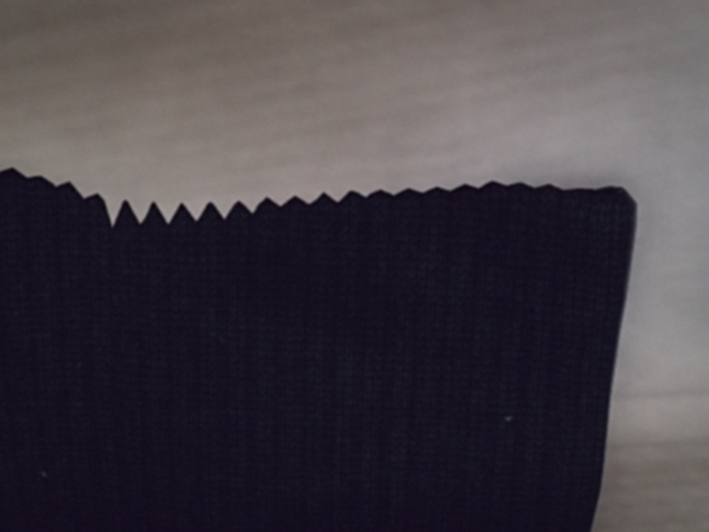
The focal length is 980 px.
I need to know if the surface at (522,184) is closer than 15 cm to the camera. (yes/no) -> yes
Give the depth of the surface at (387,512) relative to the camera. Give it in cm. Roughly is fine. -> 11 cm
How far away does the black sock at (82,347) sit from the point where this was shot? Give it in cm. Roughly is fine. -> 11 cm
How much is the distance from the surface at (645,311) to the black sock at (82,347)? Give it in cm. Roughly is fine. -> 6 cm
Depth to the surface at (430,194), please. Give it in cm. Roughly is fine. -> 10 cm
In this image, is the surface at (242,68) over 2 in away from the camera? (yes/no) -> yes
